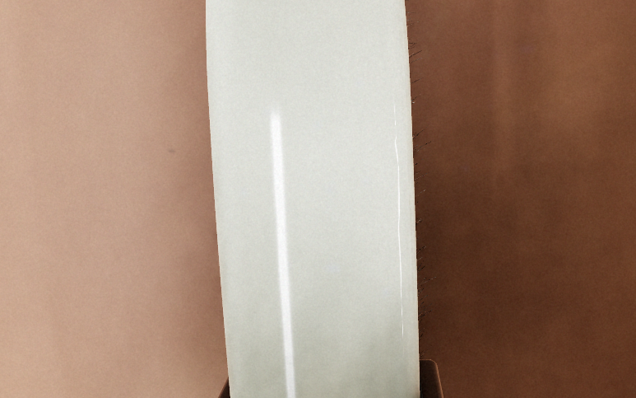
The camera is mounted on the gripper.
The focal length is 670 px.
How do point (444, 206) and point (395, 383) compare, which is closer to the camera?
point (395, 383)
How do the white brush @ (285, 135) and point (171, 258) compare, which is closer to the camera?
the white brush @ (285, 135)
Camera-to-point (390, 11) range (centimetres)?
approximately 12.1 cm
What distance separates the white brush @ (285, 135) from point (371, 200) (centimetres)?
approximately 2.0 cm
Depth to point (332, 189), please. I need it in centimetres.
approximately 12.5 cm
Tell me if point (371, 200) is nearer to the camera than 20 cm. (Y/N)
Y
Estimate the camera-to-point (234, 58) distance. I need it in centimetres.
approximately 12.4 cm
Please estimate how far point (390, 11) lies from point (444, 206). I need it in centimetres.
approximately 9.9 cm
